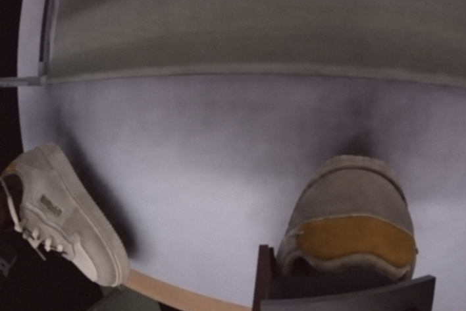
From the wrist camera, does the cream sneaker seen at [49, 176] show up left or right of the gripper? left
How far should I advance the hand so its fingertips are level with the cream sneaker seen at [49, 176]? 71 mm
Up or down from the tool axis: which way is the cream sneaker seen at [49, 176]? up
